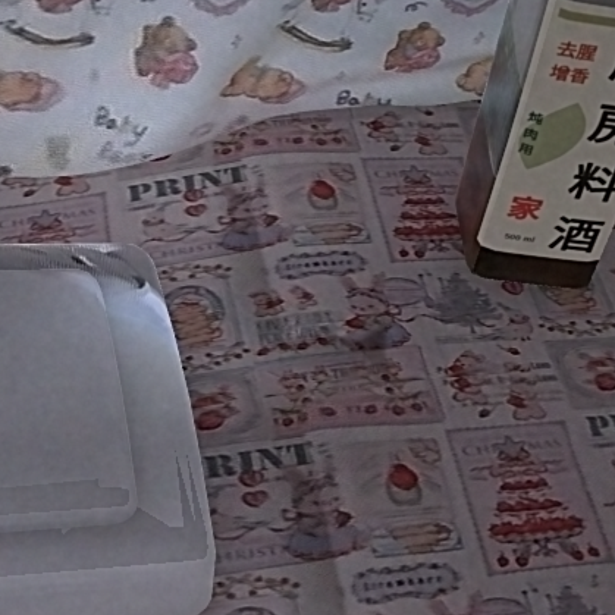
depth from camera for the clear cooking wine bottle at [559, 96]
56.8 centimeters.
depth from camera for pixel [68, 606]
49.8 centimeters.
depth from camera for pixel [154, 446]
52.7 centimeters.
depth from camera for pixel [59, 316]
55.3 centimeters.
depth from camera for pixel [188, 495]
51.4 centimeters.
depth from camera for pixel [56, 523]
49.3 centimeters.
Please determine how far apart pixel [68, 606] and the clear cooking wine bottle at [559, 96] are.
28.7 centimeters.
